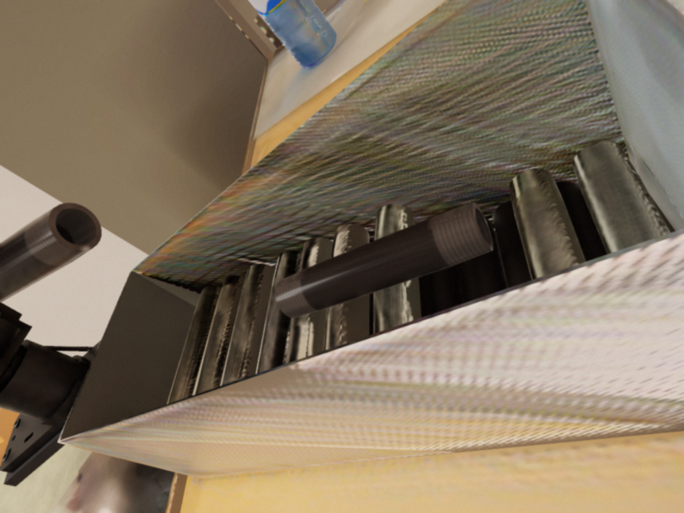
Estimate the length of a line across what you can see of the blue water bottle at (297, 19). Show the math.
Physical span ≈ 5.8 cm
Edges: (276, 36), (316, 5)
Span in pixels = √((316 − 276)² + (36 − 5)²) = 51 px
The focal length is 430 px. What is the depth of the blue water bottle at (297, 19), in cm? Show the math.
Depth = focal length × physical span / span in pixels = 430 × 5.8 / 51 = 48.9 cm
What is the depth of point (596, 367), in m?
0.111
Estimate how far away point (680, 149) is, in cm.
12.6
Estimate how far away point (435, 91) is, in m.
0.178
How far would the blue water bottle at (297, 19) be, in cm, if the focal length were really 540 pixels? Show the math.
Depth = focal length × physical span / span in pixels = 540 × 5.8 / 51 = 61.4 cm
